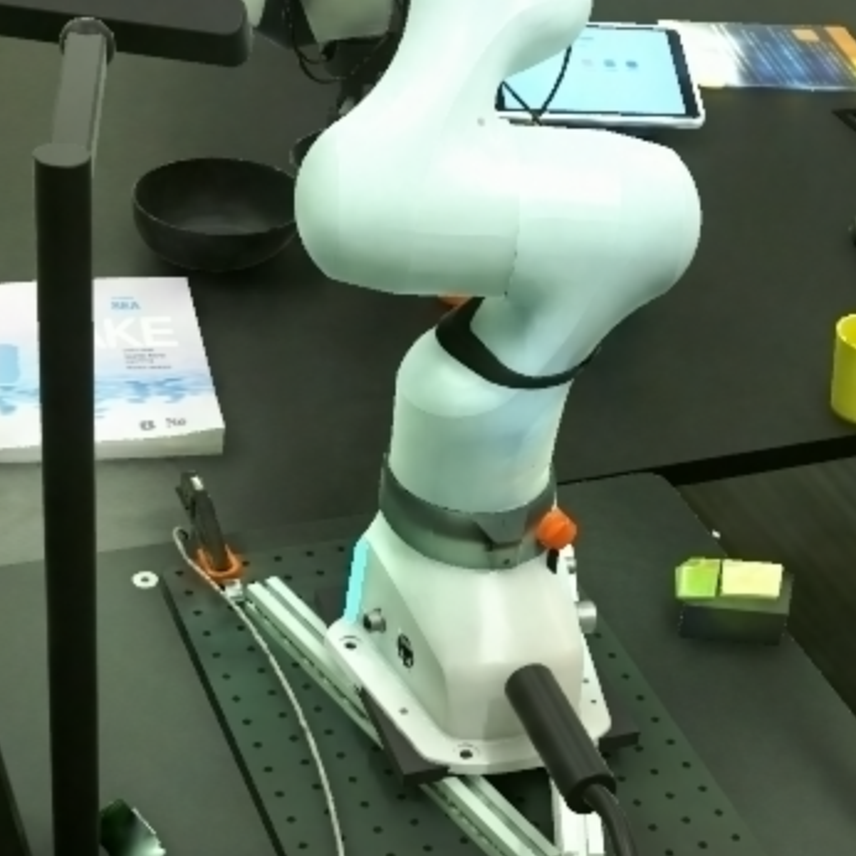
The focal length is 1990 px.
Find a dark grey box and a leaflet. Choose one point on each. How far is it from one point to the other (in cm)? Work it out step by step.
Dark grey box: at (750, 629), depth ≈ 152.8 cm
Leaflet: at (797, 55), depth ≈ 261.9 cm
Gap across the image ≈ 71.6 cm
Depth gap = 261.9 − 152.8 = 109.1 cm
Distance = √(gap across the image² + depth gap²) = √(71.6² + 109.1²) = 130.5 cm
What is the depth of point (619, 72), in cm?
235.5
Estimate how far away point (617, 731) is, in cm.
135.9
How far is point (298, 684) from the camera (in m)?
1.405
